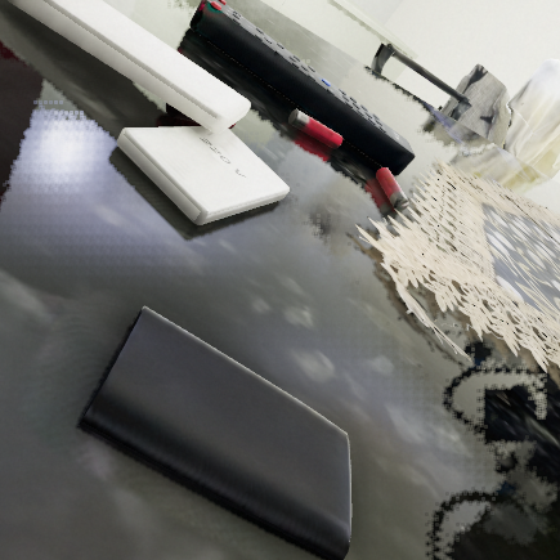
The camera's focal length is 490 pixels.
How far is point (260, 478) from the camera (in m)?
0.11
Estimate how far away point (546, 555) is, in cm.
16.7
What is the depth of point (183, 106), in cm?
21.4
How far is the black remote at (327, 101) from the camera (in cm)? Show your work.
Real size ≈ 20.1 cm
Opposite edges: (197, 7), (410, 162)
Apparent size = √((410 − 197)² + (162 − 7)²) = 263 px
Depth = focal length × real size ÷ apparent size = 490 × 20.1 ÷ 263 = 37.4 cm
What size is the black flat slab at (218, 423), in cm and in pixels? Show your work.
Real size ≈ 6.9 cm
Opposite edges: (110, 364), (351, 496)
Apparent size = √((351 − 110)² + (496 − 364)²) = 275 px
